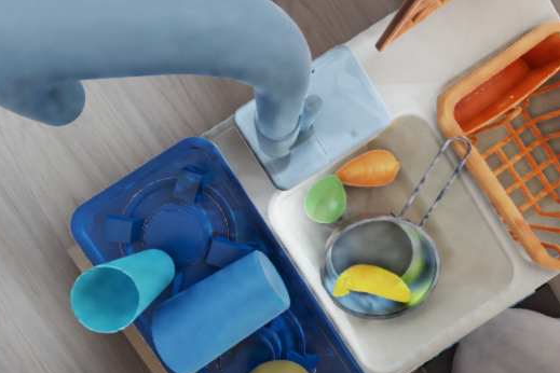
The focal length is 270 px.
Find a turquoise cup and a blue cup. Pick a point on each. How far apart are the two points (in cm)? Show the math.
Turquoise cup: at (132, 291), depth ~ 16.4 cm
Blue cup: at (217, 299), depth ~ 14.6 cm
Offset across the image ~ 5.6 cm
Depth offset = 16.4 - 14.6 = 1.8 cm
Distance = sqrt(offset across the image**2 + depth offset**2) = sqrt(5.6**2 + 1.8**2) = 5.9 cm
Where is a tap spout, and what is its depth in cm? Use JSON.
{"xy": [164, 21], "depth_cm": 5.0}
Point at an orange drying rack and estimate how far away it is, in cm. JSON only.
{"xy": [537, 67], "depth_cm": 22.2}
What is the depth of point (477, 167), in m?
0.196
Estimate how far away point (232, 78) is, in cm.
6.5
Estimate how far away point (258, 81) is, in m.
0.067
